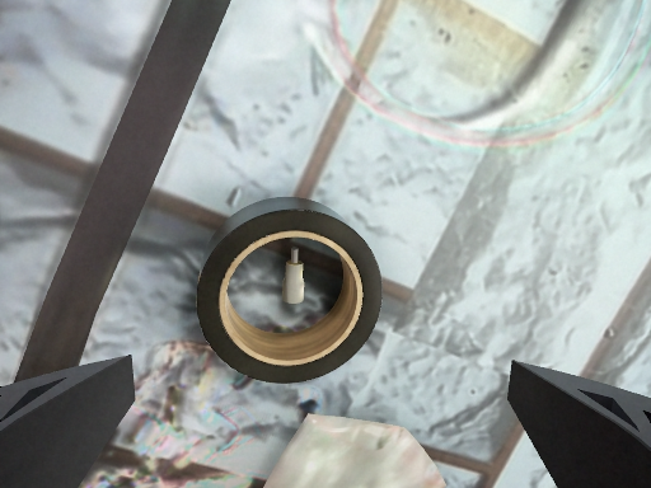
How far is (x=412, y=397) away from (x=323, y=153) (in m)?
0.100

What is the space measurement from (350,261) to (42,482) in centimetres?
9.5

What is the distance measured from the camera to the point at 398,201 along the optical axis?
0.174 metres

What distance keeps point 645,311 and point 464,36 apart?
5.29 inches

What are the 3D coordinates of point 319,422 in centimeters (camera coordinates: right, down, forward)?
(-0.2, 6.0, 17.2)

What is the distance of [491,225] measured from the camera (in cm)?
18.3

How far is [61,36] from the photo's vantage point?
0.142 metres

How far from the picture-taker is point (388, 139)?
167mm

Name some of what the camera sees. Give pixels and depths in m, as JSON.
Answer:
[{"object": "black insulating tape roll", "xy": [328, 347], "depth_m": 0.162}]

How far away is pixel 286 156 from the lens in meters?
0.163

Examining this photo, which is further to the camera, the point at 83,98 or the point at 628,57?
the point at 628,57

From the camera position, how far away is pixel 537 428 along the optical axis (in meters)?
0.106

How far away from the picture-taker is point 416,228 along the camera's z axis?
7.00 inches

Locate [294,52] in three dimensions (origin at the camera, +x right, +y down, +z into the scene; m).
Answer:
(-0.009, -0.058, 0.154)

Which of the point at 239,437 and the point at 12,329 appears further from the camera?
the point at 239,437

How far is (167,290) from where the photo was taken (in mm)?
167

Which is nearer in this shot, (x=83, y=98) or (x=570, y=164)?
(x=83, y=98)

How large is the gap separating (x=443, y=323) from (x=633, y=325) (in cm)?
8.4
